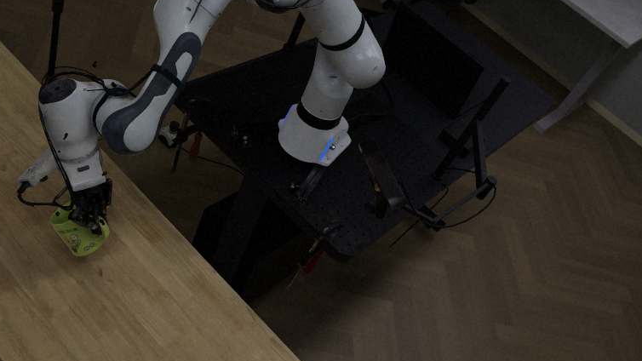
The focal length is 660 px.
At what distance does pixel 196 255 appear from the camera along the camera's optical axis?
1.620 meters

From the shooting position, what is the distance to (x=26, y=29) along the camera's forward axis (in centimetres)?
296.8

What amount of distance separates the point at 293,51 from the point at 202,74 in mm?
1195

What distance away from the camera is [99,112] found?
47.74 inches

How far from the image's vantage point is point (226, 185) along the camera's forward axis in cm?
277.2

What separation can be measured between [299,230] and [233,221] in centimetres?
32.0

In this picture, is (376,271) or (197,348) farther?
(376,271)

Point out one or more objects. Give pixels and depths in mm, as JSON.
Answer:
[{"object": "black rectangular panel", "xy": [423, 58], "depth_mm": 2190}]

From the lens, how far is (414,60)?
2.223 meters

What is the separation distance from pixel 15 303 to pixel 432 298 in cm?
180.3

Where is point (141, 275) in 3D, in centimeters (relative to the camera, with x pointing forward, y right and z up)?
(152.3, -41.7, -22.1)

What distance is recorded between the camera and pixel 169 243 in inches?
63.61

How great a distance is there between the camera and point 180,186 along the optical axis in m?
2.668

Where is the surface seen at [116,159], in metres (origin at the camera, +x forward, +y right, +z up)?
(2.640, -0.824, 0.084)

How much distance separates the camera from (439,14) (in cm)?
274.4

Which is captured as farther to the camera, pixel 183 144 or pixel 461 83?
pixel 183 144

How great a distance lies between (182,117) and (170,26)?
70.14 inches

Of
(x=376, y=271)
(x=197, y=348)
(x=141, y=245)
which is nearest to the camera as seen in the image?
(x=197, y=348)
